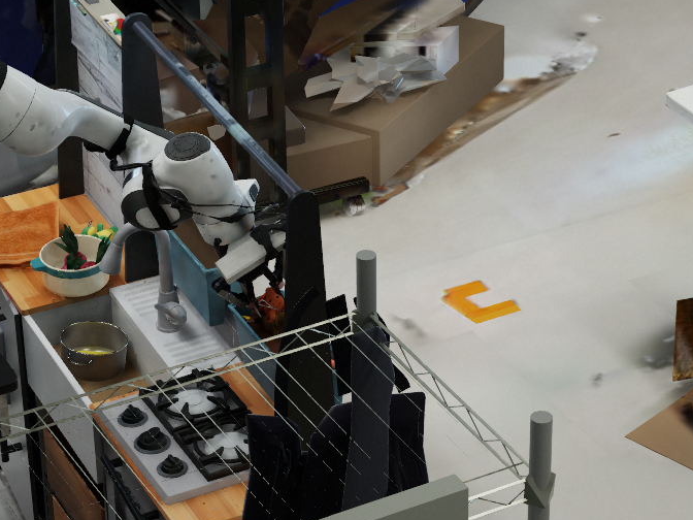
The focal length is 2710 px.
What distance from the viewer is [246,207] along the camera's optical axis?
420.1cm

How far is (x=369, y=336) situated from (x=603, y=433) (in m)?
2.124

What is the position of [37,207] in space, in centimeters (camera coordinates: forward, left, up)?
(500.6, 57.1, 9.6)

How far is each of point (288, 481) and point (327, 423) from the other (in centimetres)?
10.4

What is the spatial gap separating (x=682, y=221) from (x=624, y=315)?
425 mm

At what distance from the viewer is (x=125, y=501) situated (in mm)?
4388

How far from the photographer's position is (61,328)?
4826mm

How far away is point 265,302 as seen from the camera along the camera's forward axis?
14.194 ft

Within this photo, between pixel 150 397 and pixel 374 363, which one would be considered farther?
pixel 150 397

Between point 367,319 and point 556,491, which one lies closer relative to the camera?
point 367,319

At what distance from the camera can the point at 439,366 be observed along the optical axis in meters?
5.629

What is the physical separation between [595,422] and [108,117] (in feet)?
5.277

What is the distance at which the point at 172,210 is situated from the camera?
4.164 meters

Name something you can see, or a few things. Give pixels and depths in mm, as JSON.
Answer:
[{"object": "dark orange plush toy", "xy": [274, 303], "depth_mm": 4328}, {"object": "faucet spout", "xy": [110, 257], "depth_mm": 4610}, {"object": "metal pot", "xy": [107, 364], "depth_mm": 4728}]

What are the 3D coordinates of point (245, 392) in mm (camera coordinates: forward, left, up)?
(4538, 168, -222)

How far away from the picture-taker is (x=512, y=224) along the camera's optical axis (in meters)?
6.123

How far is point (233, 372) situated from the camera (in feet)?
15.057

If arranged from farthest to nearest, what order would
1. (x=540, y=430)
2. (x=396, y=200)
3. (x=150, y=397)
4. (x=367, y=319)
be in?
1. (x=396, y=200)
2. (x=150, y=397)
3. (x=367, y=319)
4. (x=540, y=430)
